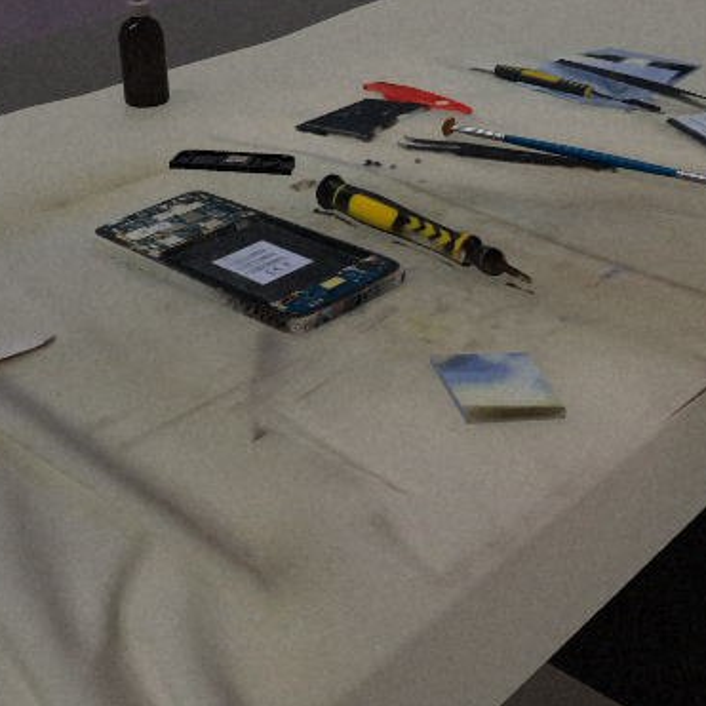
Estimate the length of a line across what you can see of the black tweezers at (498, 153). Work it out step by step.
True size ≈ 11.8 cm
Edges: (398, 142), (618, 167)
Size in pixels = √((618 - 398)² + (167 - 142)²) = 221 px
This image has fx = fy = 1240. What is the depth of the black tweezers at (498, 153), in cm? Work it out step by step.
Distance = focal length · true size / size in pixels = 1240 · 11.8 / 221 = 66.2 cm
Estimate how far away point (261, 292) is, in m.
0.53
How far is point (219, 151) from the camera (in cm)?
67.5
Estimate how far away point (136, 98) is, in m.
0.75
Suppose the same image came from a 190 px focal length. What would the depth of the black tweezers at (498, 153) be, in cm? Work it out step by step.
Distance = focal length · true size / size in pixels = 190 · 11.8 / 221 = 10.1 cm
